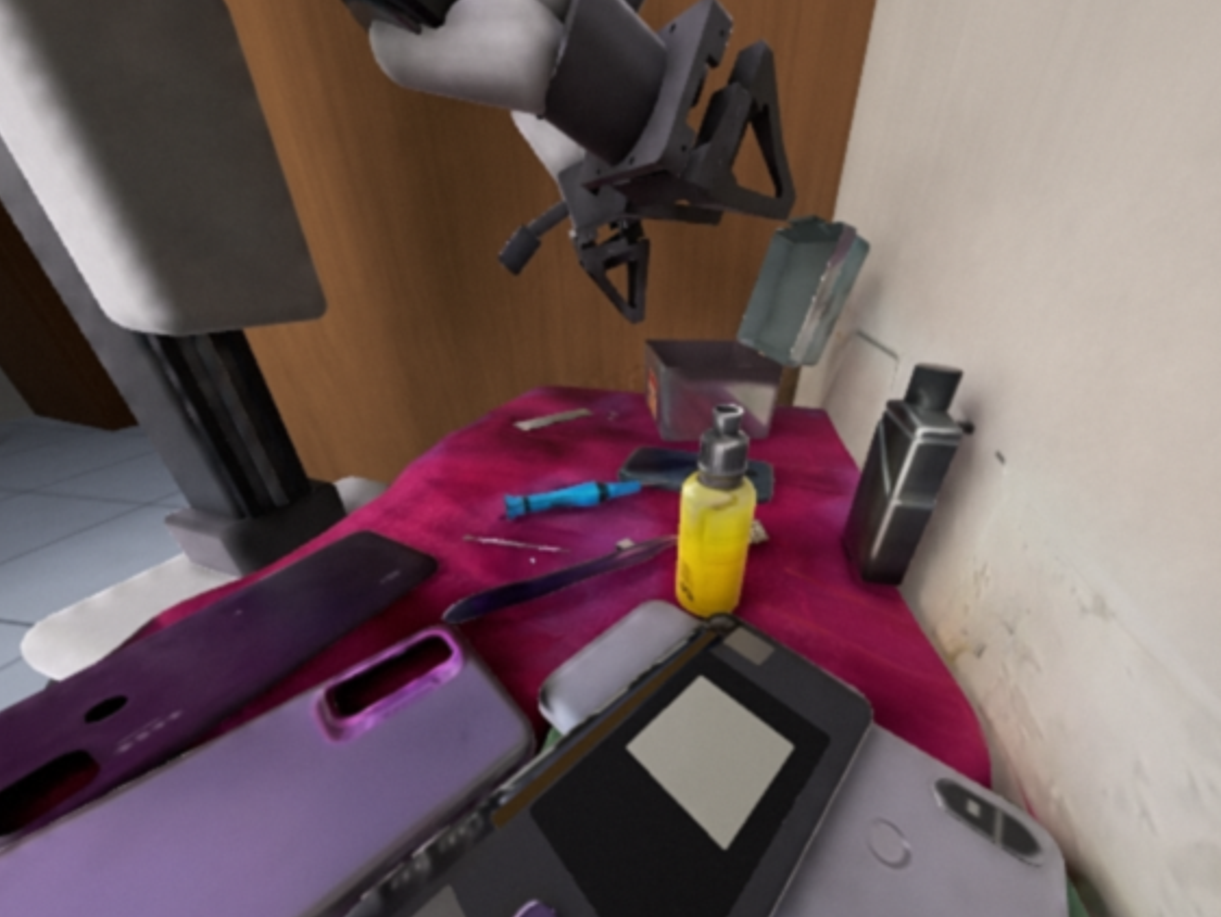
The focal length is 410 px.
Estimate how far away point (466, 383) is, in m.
0.848
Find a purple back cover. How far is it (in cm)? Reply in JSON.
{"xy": [235, 657], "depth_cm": 17.8}
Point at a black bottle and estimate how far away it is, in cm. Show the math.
Location: (904, 446)
Opposite edges: (862, 579), (927, 410)
Span in the image = √((927 - 862)² + (579 - 410)²) = 181 px
Real span ≈ 9.7 cm
Distance = focal length · real span / span in the image = 410 · 9.7 / 181 = 22.0 cm
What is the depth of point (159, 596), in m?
0.556
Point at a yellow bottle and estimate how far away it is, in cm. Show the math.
Location: (702, 572)
Opposite edges: (678, 540), (747, 548)
Span in the image = √((747 - 678)² + (548 - 540)²) = 69 px
Real span ≈ 3.3 cm
Distance = focal length · real span / span in the image = 410 · 3.3 / 69 = 19.6 cm
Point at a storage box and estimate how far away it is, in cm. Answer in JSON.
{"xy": [798, 268], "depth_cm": 45.0}
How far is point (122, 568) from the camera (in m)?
0.884
